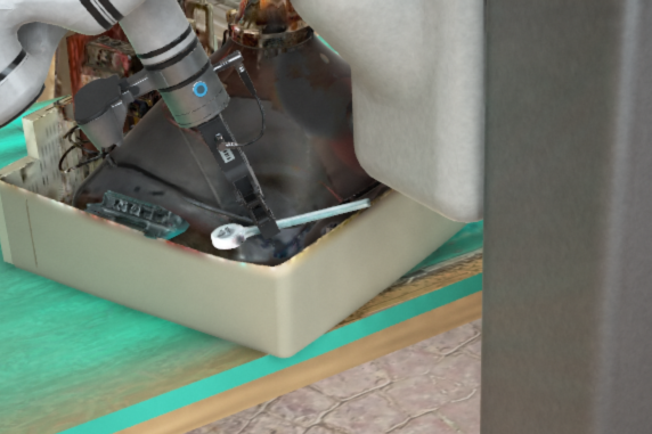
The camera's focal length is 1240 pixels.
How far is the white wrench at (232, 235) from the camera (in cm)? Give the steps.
Actual span ≈ 4.9 cm
Edge pixels: (212, 239), (259, 230)
Apparent span = sqrt((259 - 212)^2 + (239 - 230)^2) = 48 px
Distance from the camera = focal length * actual span / apparent span = 1240 * 4.9 / 48 = 126.6 cm
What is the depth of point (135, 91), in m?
1.155
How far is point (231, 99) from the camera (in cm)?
136.1
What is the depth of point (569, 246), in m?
0.968
